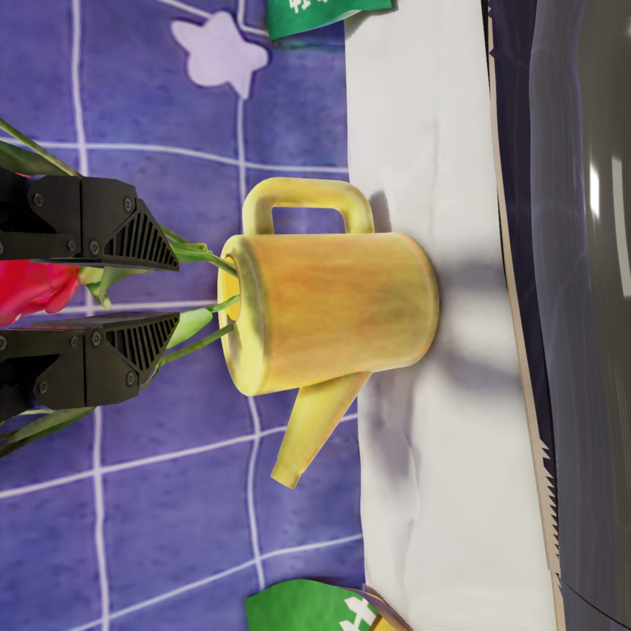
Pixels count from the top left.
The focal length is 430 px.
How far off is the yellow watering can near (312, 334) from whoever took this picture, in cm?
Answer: 23.3 centimetres.
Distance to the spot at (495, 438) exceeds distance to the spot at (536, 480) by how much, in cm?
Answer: 3.2 centimetres.
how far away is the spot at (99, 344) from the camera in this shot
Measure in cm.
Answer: 13.9 centimetres.
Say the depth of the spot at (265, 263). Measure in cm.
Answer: 22.9 centimetres.
